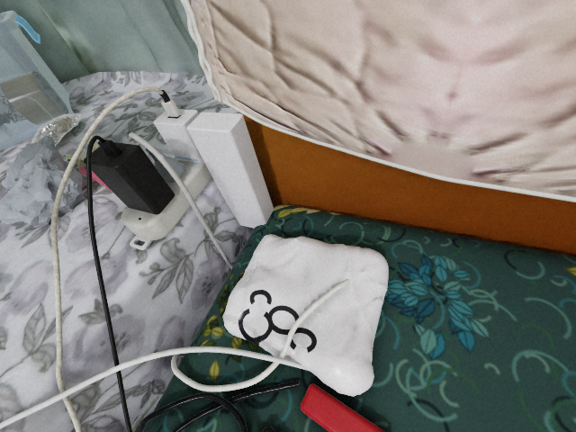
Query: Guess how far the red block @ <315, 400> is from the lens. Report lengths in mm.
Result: 212 mm
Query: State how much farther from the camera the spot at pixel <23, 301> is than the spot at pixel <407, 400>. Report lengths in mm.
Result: 49 mm
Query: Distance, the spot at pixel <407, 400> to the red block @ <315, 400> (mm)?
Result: 75 mm
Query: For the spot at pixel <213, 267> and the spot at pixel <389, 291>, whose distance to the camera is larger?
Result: the spot at pixel <213, 267>
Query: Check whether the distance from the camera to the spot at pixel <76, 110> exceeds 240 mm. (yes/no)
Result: yes
